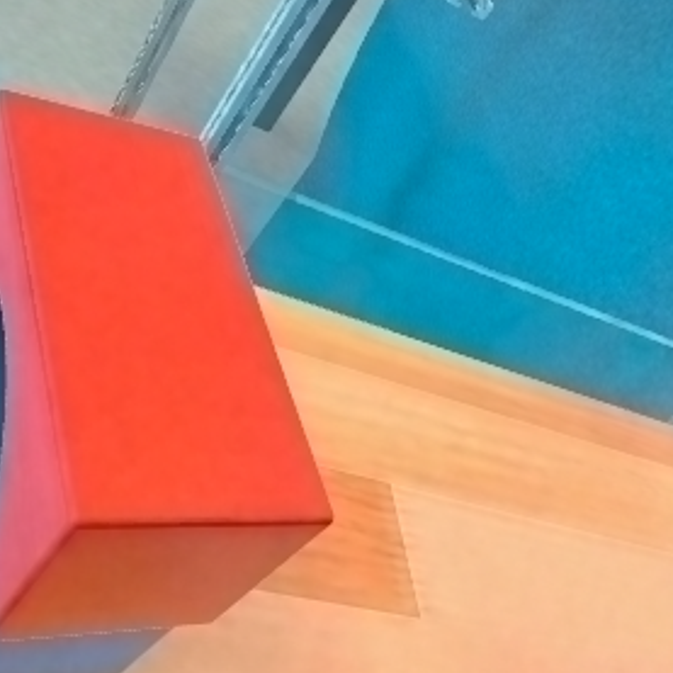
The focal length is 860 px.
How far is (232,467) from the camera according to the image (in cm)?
8.6

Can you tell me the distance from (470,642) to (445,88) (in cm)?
55.3

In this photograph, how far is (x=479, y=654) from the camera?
0.172 meters

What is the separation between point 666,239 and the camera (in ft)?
1.496

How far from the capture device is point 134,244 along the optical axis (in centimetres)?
9.9

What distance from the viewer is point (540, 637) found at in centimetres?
18.5

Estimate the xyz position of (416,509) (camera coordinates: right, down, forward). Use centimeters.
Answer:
(1.6, 3.7, 18.8)

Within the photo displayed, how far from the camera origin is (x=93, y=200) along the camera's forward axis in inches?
3.91

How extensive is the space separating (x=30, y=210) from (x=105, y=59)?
50.23 inches

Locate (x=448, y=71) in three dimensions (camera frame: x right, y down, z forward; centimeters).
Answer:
(8.0, -19.9, 66.8)

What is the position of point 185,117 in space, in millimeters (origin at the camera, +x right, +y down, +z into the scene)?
(-232, -330, 1285)

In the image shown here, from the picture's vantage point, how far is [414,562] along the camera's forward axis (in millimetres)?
178

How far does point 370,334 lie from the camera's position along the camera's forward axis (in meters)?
0.220

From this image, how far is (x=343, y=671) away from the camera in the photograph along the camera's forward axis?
0.494 ft
